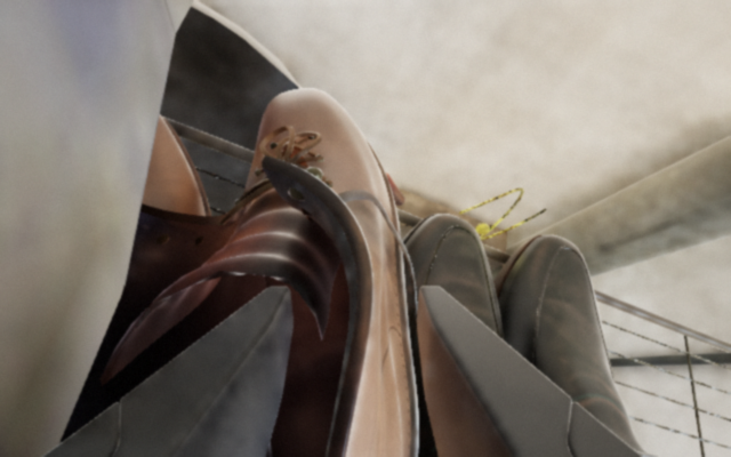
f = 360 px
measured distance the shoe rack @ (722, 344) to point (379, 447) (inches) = 19.5
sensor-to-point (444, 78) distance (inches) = 19.4
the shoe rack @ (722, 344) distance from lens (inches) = 16.1
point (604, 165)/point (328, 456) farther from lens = point (604, 165)
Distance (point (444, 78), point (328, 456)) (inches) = 20.0
